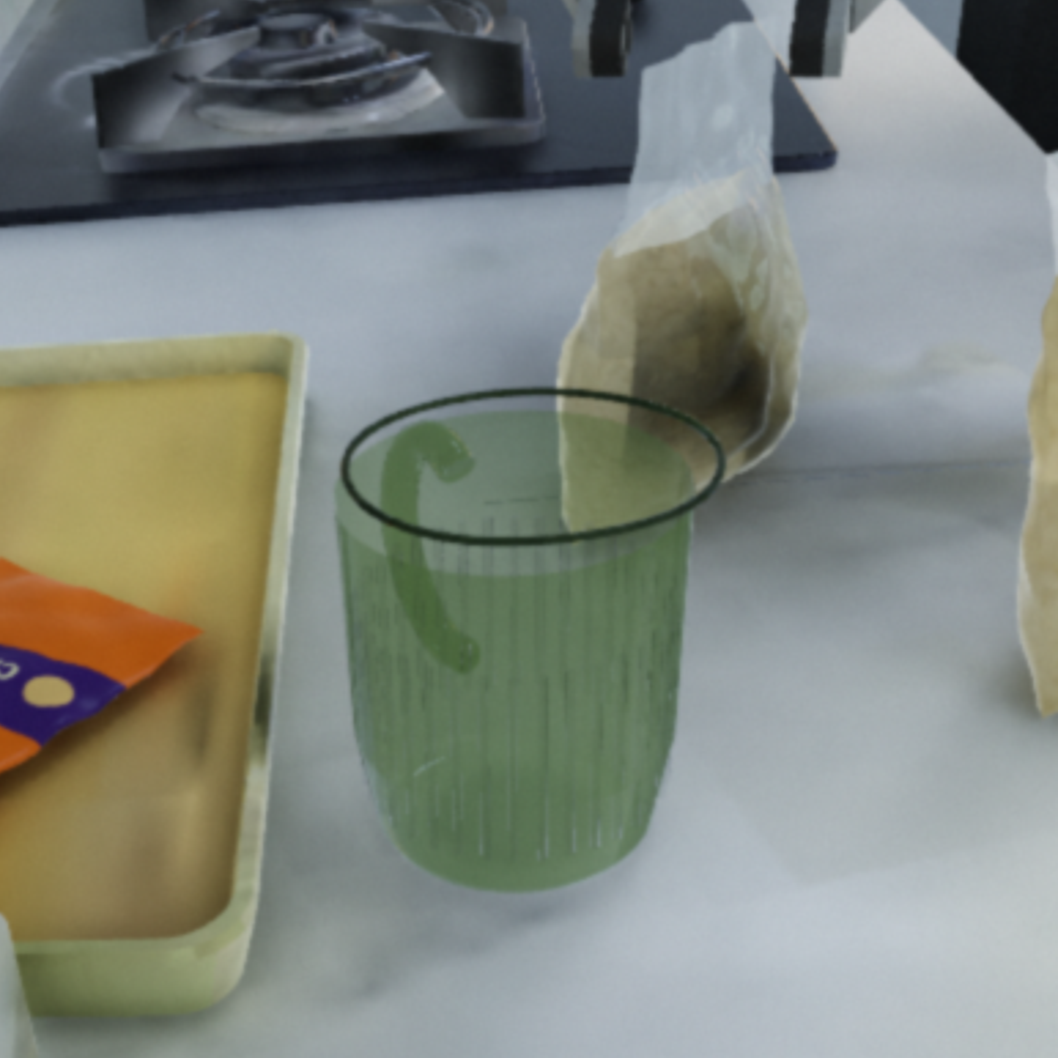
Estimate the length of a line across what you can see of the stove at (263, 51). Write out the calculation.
True span: about 17.5 cm
Opposite edges: (129, 61), (487, 35)
Span in pixels = sqrt((487 - 129)^2 + (61 - 35)^2) = 359 px
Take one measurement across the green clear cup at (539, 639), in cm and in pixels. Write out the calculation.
True span: about 7.8 cm
Opposite edges: (343, 605), (682, 665)
Span in pixels = sqrt((682 - 343)^2 + (665 - 605)^2) = 344 px
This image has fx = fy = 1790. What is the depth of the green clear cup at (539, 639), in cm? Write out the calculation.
Distance from the camera = focal length * true span / span in pixels = 1790 * 7.8 / 344 = 40.6 cm
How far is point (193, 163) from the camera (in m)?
0.88
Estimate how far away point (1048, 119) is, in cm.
116.5
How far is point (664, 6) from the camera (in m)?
1.05
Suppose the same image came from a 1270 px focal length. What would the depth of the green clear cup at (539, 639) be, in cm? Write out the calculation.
Distance from the camera = focal length * true span / span in pixels = 1270 * 7.8 / 344 = 28.8 cm
